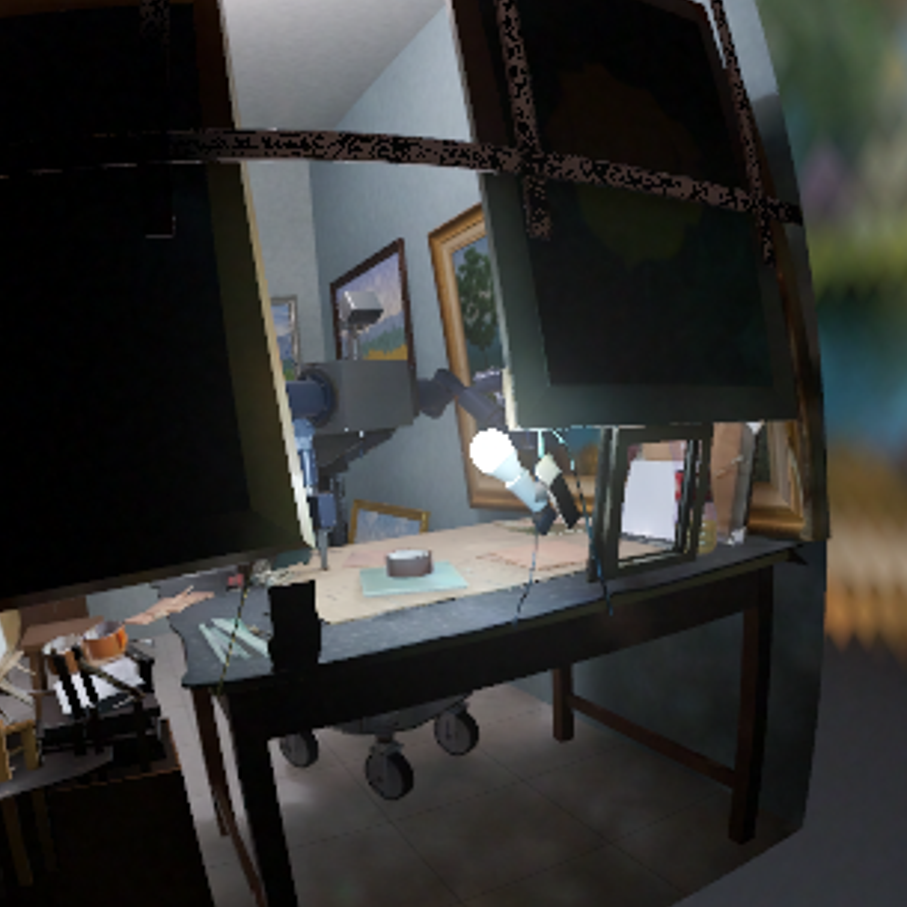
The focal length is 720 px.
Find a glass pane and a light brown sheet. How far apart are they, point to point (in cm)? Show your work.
Glass pane: pixel (438, 581), depth ~ 138.8 cm
Light brown sheet: pixel (560, 554), depth ~ 156.2 cm
Gap in the image plane ~ 28.5 cm
Depth gap = 156.2 - 138.8 = 17.4 cm
Total distance = sqrt(gap in the image plane**2 + depth gap**2) = sqrt(28.5**2 + 17.4**2) = 33.4 cm
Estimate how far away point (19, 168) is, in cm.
78.9
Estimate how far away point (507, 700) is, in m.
2.761
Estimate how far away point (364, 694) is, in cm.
112.6
